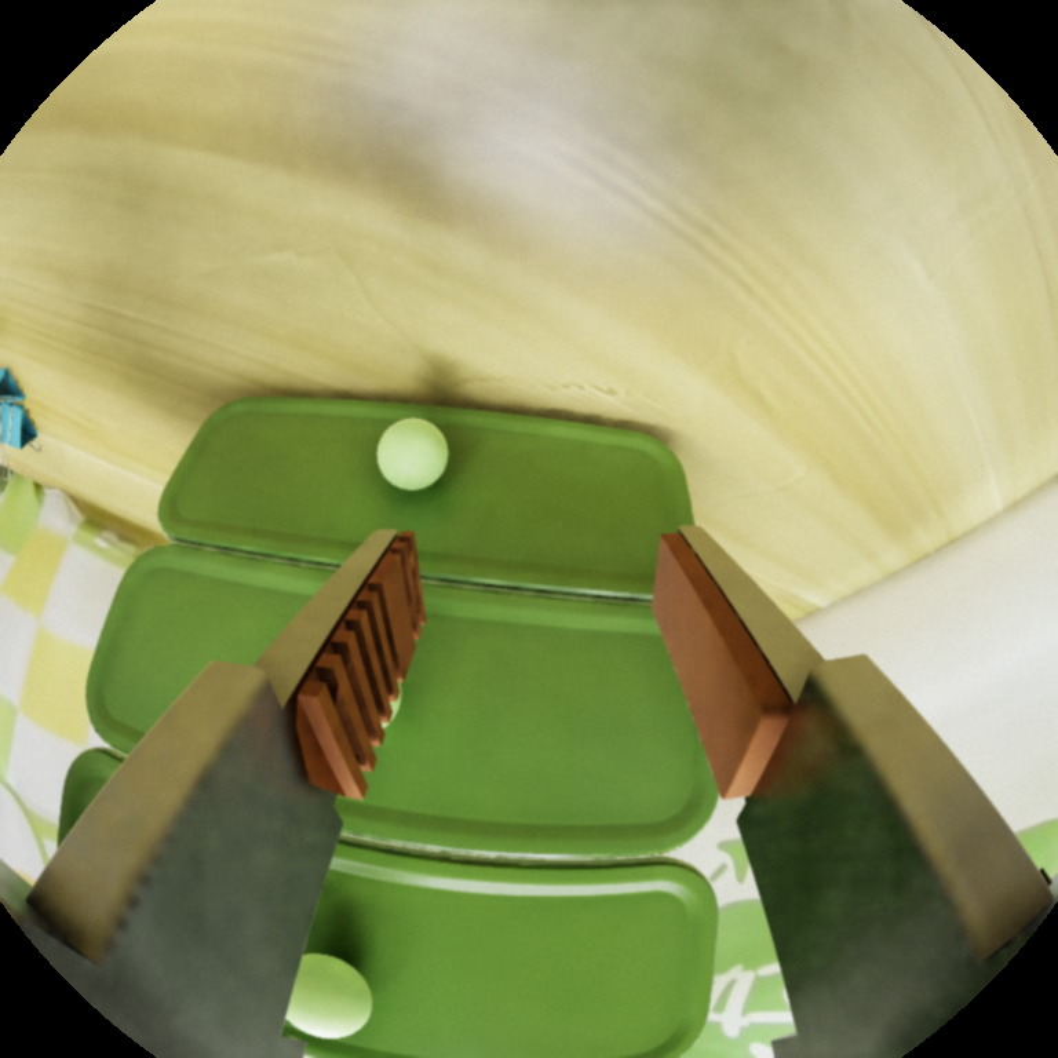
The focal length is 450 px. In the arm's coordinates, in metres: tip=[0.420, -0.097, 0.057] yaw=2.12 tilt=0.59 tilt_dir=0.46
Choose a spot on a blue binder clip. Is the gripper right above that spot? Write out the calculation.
Blue binder clip: at (33, 431)
Spot straight below the gripper: (552, 287)
Gap right in the picture ≈ -0.357 m
Gap up in the picture ≈ -0.029 m
Picture right, in the arm's axes = (cos(yaw), sin(yaw)) = (cos(2.12), sin(2.12)) = (-0.522, 0.853)
Picture up, in the arm's axes = (-sin(yaw), cos(yaw)) = (-0.853, -0.522)
Move = gap right · picture right + gap up · picture up = -0.357 · (-0.522, 0.853) + (-0.029) · (-0.853, -0.522) = (0.211, -0.289) m
Goal = tip + move = (0.420, -0.097) + (0.211, -0.289) = (0.631, -0.386) m
Distance to move = √(0.211² + (-0.289)²) = 0.358 m
Lined up (within 0.02 m)? 0.358 ≥ 0.02, so no
